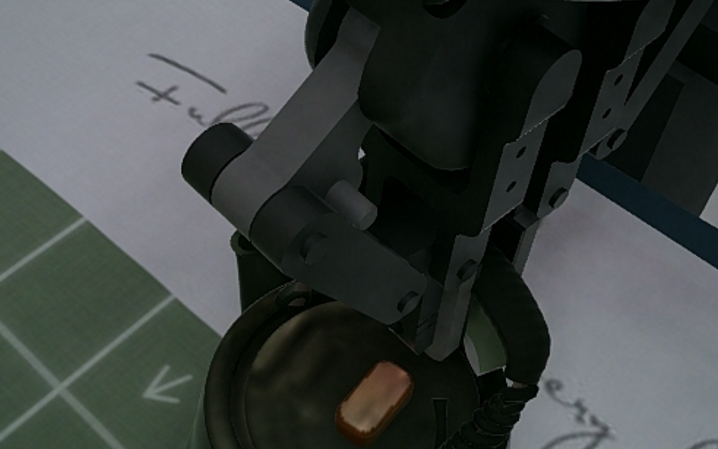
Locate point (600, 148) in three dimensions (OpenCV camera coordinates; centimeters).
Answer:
(5.2, -1.7, 22.1)

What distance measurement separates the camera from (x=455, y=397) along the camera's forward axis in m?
0.25

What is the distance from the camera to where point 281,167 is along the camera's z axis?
150mm

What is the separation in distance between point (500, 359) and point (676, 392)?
4.65 inches

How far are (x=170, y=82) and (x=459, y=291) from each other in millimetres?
221

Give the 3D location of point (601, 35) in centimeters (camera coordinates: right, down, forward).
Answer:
(4.2, -3.2, 17.5)

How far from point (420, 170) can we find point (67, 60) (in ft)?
0.85

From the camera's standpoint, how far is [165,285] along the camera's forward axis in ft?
1.12

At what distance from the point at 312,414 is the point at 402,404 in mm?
22

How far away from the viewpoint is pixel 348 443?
0.24 m

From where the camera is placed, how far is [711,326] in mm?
347

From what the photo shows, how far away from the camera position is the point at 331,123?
14.9 cm

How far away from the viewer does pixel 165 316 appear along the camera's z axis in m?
0.34

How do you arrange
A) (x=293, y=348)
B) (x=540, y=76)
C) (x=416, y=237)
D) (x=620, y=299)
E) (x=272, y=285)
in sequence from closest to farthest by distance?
(x=540, y=76)
(x=416, y=237)
(x=293, y=348)
(x=272, y=285)
(x=620, y=299)

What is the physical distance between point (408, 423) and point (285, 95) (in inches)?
7.46

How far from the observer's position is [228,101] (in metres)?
0.40

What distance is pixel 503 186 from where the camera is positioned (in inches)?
7.03

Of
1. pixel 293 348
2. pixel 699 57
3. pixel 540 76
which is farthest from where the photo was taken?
pixel 699 57

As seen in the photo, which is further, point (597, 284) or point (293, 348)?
point (597, 284)

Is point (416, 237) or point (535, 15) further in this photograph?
point (416, 237)

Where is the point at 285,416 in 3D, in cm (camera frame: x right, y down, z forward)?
(-1.8, 4.7, 24.6)

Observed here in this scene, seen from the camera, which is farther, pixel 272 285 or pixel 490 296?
pixel 272 285

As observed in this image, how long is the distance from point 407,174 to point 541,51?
0.05 meters
